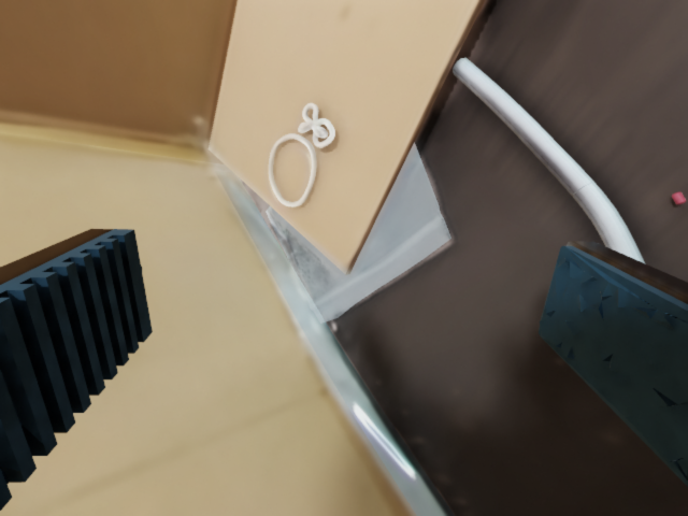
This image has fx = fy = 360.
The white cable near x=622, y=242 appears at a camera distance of 4 inches.
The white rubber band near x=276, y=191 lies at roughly 9 inches from the camera.
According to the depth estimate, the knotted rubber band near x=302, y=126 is 8 inches from the camera.
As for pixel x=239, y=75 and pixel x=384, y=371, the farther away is pixel x=239, y=75.
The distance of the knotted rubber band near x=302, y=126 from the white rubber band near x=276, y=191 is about 2 inches.
